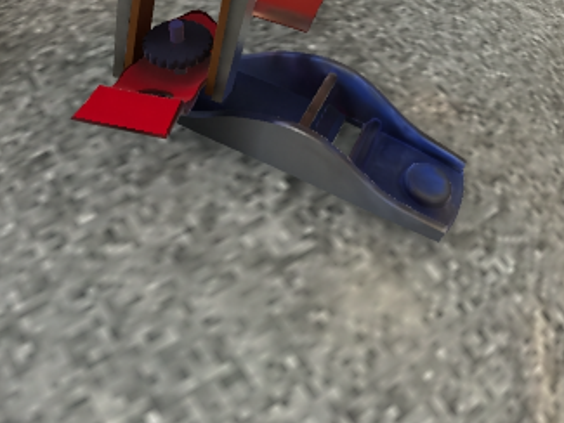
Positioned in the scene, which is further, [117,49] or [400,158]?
[400,158]

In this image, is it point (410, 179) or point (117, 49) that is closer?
point (117, 49)

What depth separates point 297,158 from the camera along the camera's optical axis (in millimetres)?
192

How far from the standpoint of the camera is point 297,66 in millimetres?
211

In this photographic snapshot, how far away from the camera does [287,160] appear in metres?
0.20

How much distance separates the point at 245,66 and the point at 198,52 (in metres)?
0.05

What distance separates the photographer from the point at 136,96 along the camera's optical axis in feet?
0.50

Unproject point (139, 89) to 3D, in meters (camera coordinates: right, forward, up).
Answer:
(-0.047, 0.172, 0.042)

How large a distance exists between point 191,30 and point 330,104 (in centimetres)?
6.7

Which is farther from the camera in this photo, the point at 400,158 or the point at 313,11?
the point at 313,11

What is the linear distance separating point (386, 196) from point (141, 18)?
0.351ft

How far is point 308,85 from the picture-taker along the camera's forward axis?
21.6cm

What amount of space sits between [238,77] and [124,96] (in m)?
0.08

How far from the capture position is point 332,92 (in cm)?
21.4

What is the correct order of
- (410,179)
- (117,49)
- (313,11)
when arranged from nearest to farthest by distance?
(117,49)
(410,179)
(313,11)

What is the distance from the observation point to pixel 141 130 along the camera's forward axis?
0.14m

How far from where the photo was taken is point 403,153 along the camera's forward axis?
0.21 meters

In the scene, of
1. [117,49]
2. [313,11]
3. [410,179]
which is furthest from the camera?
[313,11]

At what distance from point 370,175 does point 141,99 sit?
0.09 metres

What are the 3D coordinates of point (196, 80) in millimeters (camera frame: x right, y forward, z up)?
(-29, 183, 47)

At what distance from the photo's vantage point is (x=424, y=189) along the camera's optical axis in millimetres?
203

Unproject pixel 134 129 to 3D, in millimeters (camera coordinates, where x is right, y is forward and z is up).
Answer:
(-41, 144, 24)

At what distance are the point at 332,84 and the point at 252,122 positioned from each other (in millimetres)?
39
